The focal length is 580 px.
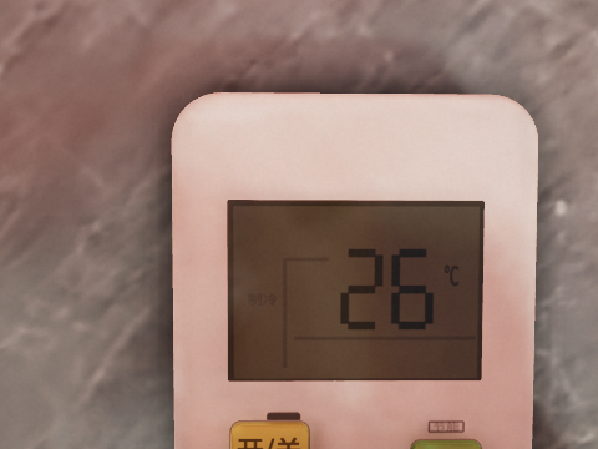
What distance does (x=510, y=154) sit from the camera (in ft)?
0.271

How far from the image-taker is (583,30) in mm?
99

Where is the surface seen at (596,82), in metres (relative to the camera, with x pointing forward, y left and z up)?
(0.099, -0.052, 0.025)

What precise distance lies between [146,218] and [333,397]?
4.5 centimetres

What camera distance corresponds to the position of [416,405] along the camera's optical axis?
3.33 inches

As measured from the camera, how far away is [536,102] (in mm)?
100

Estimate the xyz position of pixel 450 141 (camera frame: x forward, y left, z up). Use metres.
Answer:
(0.083, -0.022, 0.012)

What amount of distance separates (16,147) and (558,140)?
9.4 cm

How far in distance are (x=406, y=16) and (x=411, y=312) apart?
0.051m

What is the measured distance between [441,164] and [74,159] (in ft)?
0.205

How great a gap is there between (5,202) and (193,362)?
0.046m

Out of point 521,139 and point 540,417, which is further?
point 540,417

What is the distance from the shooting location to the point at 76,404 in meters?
0.104

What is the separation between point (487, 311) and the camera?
0.084 m

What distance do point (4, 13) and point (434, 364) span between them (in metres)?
0.092

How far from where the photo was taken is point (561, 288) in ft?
0.332

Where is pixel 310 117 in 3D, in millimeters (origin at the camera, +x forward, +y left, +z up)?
(83, -2, 15)

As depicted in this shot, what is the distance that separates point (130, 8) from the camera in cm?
10.0

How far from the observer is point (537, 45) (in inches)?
3.90
